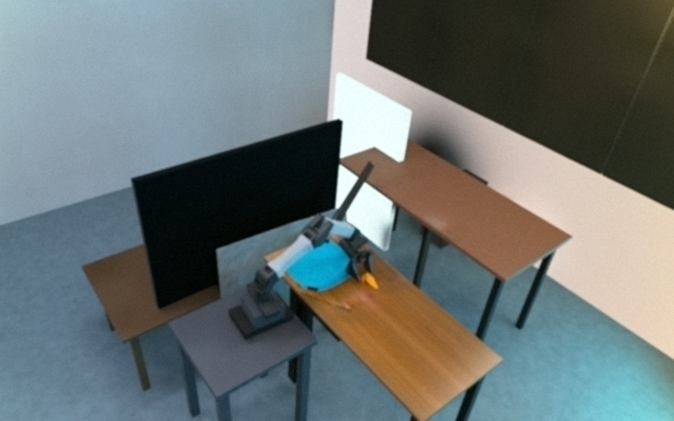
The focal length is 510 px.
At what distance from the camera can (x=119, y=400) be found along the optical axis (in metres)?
2.599

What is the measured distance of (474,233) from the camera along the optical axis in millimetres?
2692

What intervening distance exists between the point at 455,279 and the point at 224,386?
1.983 m

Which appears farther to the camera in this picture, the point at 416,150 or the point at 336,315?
the point at 416,150

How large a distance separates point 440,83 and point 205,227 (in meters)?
2.142

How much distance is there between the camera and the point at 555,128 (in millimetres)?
3091

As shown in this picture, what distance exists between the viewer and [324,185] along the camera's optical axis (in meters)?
2.743

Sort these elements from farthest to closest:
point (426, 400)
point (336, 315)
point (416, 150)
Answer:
point (416, 150)
point (336, 315)
point (426, 400)

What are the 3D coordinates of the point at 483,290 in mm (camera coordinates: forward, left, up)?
(3430, -982, -536)

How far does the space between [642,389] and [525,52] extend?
205.4 centimetres

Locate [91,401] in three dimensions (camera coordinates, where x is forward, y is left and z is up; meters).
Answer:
(2.582, 1.241, -0.965)

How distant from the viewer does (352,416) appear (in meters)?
2.619

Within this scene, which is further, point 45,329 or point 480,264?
point 45,329

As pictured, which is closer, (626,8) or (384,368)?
(384,368)

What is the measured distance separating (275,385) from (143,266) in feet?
3.098

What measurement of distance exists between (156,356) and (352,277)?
1278mm

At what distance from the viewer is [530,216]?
9.381 ft

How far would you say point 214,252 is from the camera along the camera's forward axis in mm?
2481

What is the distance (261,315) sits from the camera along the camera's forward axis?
82.46 inches

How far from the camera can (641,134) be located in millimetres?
2714

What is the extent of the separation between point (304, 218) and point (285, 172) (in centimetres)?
35.7

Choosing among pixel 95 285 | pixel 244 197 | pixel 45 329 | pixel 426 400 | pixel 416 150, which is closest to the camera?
pixel 426 400

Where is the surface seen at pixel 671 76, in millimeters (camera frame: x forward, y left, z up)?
(2515, -1646, 659)
